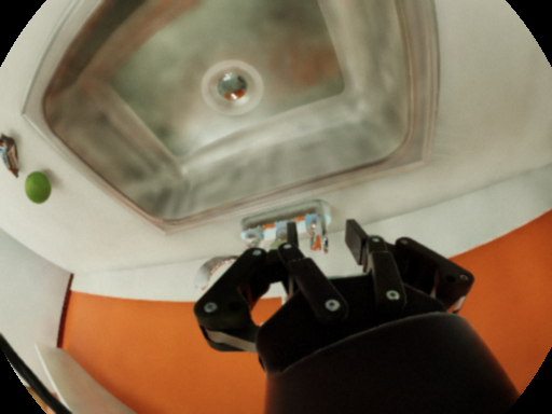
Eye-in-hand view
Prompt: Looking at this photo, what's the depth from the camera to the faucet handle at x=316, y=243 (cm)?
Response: 27.5 cm

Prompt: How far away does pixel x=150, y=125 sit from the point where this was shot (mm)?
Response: 304 mm

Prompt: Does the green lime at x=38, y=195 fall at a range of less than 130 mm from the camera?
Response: no

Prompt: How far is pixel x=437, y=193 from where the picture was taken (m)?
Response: 0.297 m

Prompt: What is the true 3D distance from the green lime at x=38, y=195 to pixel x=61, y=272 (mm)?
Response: 1125 mm

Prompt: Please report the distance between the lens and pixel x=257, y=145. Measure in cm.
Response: 34.1 cm

